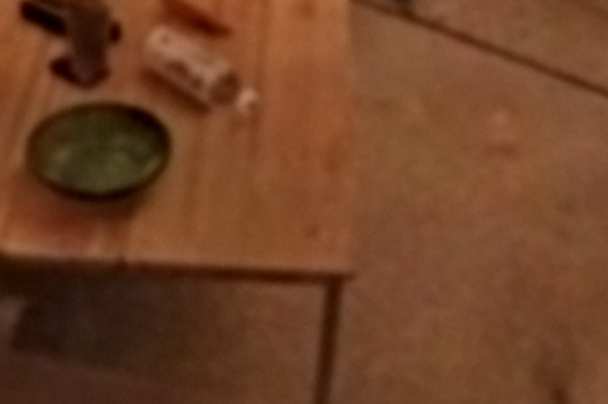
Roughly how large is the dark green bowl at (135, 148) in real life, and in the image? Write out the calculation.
Physical size: about 19.0 cm
Opposite edges: (24, 153), (170, 153)
Size in the image = 170 - 24 = 146 px
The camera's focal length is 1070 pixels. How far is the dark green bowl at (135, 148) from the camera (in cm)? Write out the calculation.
Depth = focal length * physical size / size in the image = 1070 * 19.0 / 146 = 139.2 cm
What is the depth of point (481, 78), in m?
2.50
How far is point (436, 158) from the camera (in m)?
2.26
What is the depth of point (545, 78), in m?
2.52
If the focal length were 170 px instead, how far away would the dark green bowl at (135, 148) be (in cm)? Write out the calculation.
Depth = focal length * physical size / size in the image = 170 * 19.0 / 146 = 22.1 cm
